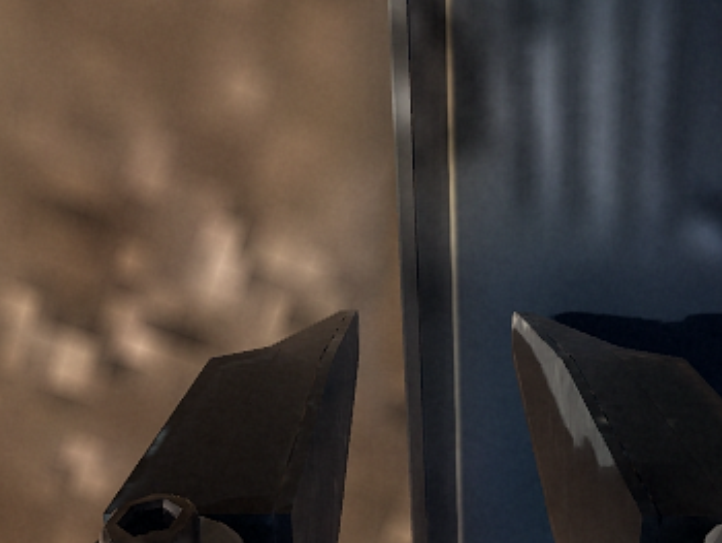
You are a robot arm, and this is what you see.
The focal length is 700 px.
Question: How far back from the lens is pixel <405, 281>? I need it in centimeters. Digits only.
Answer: 12.4

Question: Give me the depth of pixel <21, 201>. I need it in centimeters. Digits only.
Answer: 13.1

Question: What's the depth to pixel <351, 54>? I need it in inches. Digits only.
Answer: 4.7

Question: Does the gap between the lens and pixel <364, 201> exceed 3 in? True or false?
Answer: true

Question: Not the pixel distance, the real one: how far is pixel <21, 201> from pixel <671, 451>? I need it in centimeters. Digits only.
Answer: 11.8

